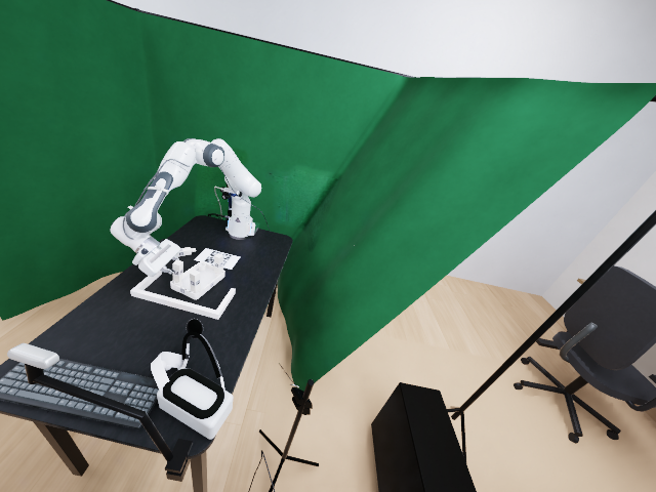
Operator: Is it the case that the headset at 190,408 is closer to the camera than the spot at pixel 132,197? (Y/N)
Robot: Y
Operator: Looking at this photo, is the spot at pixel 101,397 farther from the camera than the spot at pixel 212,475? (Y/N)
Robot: N
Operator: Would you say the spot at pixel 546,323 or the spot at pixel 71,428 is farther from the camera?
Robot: The spot at pixel 546,323
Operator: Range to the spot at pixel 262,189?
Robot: 78.1 inches
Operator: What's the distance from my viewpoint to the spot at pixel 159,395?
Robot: 26.6 inches
